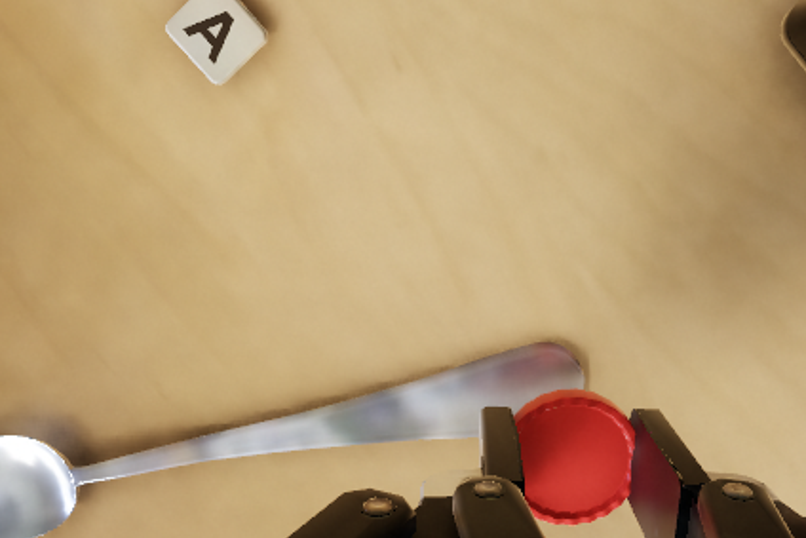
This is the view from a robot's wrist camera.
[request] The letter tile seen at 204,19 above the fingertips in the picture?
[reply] yes
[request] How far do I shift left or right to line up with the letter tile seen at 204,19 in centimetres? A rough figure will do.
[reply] 9 centimeters left
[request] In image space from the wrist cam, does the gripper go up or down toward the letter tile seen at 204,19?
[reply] up
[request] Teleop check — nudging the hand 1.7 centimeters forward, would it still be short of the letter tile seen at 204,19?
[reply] yes
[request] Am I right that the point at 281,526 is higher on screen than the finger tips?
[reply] no
